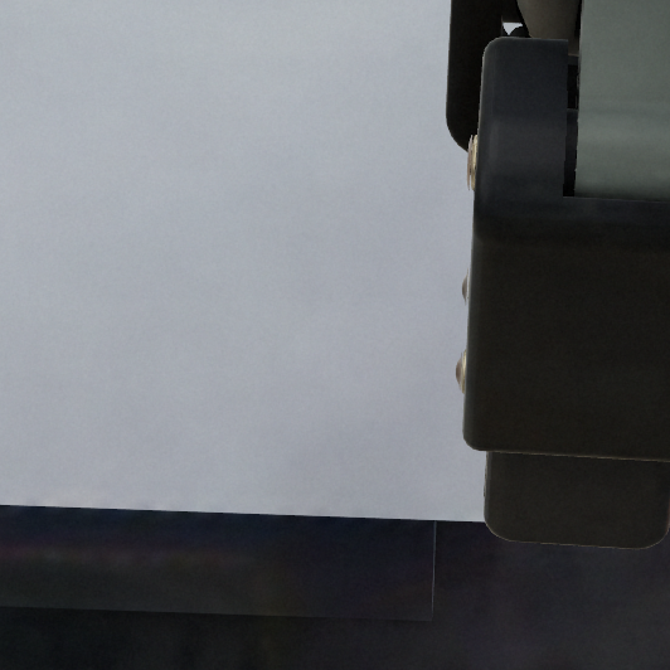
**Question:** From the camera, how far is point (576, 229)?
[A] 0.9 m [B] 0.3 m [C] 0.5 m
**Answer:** B

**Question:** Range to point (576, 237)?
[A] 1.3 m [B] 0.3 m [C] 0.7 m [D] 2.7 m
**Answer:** B

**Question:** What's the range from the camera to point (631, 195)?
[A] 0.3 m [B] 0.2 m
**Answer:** A

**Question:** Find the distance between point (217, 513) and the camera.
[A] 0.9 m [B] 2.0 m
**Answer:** B

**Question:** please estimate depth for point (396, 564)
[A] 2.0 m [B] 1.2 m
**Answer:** A

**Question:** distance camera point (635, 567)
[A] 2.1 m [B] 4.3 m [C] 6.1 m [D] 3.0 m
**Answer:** A

